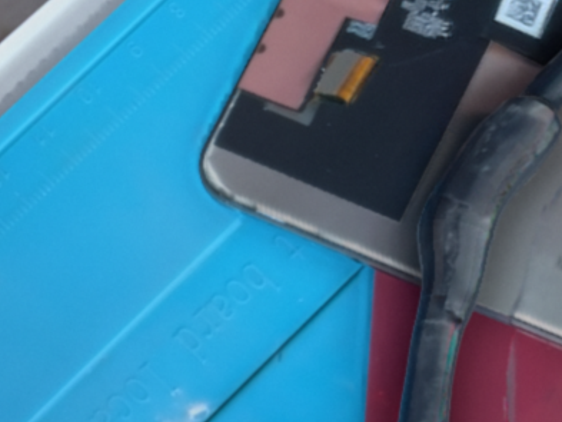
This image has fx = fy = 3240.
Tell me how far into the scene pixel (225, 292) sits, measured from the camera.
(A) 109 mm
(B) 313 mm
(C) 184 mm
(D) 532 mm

D

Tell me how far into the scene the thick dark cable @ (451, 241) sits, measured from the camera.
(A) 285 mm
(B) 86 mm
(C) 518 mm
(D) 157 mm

C

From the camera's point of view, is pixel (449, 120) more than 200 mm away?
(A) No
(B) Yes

B

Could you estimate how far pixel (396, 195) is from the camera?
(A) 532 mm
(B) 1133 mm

A

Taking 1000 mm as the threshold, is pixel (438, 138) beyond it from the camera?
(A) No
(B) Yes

A

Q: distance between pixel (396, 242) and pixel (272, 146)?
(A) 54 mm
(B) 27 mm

B

